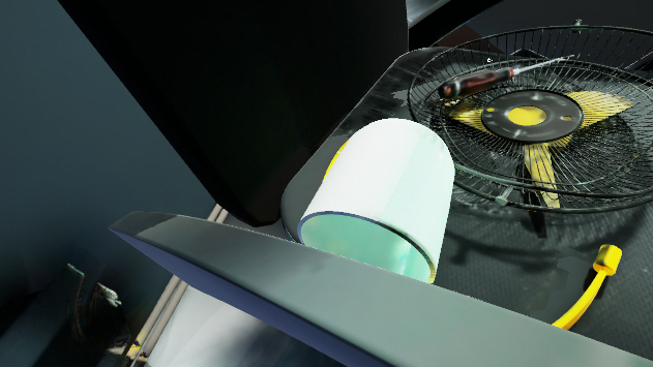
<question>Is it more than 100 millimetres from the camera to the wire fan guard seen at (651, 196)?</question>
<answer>yes</answer>
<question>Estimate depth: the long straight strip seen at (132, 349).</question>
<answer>It's about 863 millimetres away.</answer>
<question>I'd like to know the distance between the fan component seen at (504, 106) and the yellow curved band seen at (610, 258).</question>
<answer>It's about 209 millimetres.</answer>
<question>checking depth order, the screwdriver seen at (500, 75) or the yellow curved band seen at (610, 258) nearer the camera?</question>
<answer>It looks like the yellow curved band is nearer.</answer>
